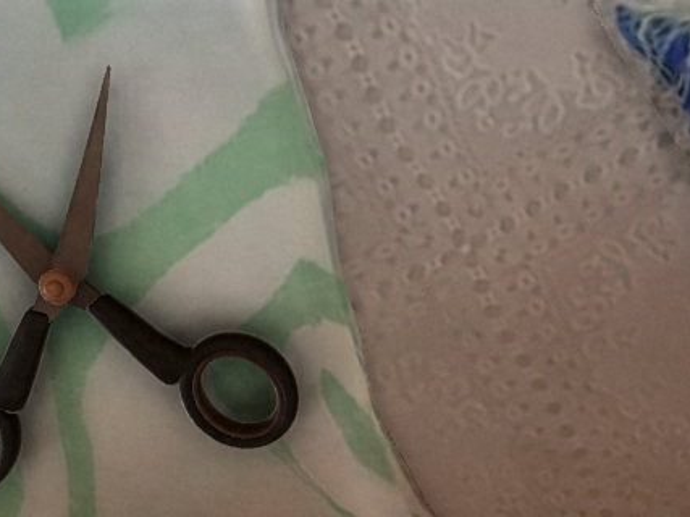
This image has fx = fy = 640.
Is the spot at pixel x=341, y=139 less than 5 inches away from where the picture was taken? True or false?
False
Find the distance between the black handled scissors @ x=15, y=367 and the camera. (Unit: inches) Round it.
Maybe 7 inches.
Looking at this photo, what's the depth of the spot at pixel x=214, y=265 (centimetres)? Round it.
About 18 centimetres from the camera.
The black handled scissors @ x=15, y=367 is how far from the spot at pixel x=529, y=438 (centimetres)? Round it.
About 16 centimetres apart.
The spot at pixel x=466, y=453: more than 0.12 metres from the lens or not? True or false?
True
